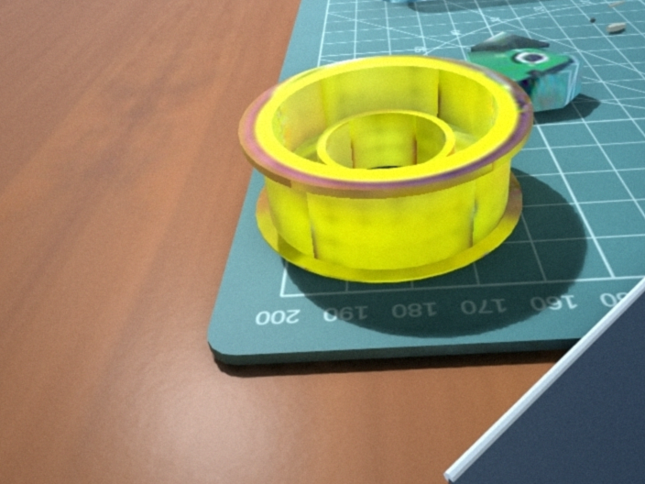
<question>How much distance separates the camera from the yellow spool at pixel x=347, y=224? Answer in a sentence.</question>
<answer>The yellow spool at pixel x=347, y=224 sits 0.094 m from the camera.</answer>
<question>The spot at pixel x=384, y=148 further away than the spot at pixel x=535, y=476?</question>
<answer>yes</answer>
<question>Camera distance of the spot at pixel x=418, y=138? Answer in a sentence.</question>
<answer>The distance between the lens and the spot at pixel x=418, y=138 is 0.117 m.</answer>
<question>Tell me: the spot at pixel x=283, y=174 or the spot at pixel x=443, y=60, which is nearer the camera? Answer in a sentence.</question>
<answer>The nearer to the camera, of the spot at pixel x=283, y=174 and the spot at pixel x=443, y=60, is the spot at pixel x=283, y=174.</answer>
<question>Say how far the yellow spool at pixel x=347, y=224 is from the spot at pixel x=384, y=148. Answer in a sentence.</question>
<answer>As the crow flies, the yellow spool at pixel x=347, y=224 to the spot at pixel x=384, y=148 is 0.032 m.</answer>
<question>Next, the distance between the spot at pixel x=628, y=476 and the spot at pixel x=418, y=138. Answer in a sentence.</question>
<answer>From the spot at pixel x=628, y=476 to the spot at pixel x=418, y=138 it is 0.070 m.</answer>
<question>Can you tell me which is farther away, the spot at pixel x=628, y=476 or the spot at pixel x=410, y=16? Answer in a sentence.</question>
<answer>Between the spot at pixel x=628, y=476 and the spot at pixel x=410, y=16, the more distant from the lens is the spot at pixel x=410, y=16.</answer>
